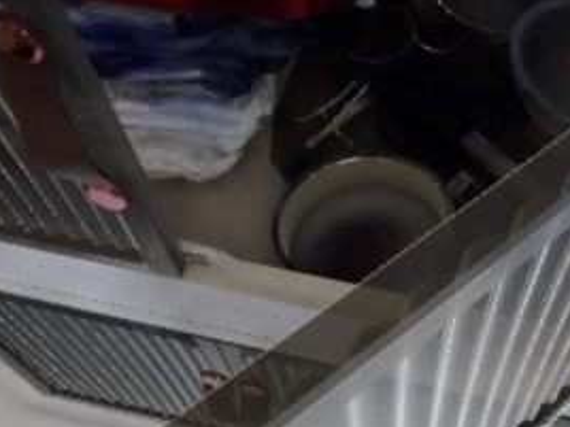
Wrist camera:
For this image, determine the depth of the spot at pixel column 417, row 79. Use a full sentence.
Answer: Along the camera's viewing axis, the spot at pixel column 417, row 79 is 43.4 centimeters out.
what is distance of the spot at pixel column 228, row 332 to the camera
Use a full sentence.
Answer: Looking through the camera, the spot at pixel column 228, row 332 is about 37.3 centimeters away.
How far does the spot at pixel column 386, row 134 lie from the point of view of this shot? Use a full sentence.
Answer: Relative to the camera, the spot at pixel column 386, row 134 sits at a depth of 40.4 centimeters.
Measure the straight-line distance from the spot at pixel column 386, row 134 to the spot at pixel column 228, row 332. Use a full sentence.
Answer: The spot at pixel column 386, row 134 and the spot at pixel column 228, row 332 sit about 14.0 centimeters from each other.
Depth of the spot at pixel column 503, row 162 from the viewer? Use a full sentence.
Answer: The spot at pixel column 503, row 162 lies at roughly 36.2 centimeters from the camera.
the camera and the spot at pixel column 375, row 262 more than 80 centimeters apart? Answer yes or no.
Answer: No
